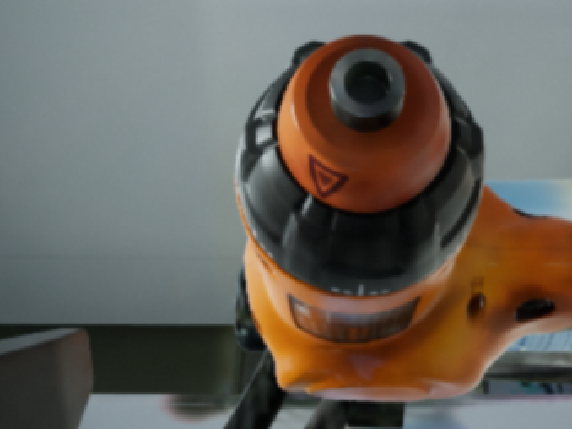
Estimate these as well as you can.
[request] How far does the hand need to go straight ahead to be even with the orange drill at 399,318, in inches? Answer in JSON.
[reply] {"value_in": 2.9}
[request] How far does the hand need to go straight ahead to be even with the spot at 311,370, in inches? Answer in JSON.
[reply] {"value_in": 3.7}
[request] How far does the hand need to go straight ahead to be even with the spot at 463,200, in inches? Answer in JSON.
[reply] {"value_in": 1.3}
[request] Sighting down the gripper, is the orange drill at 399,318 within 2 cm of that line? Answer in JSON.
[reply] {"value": false}
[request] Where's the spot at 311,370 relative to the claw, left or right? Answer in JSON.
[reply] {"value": "left"}
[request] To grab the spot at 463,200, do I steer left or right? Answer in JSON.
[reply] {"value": "right"}
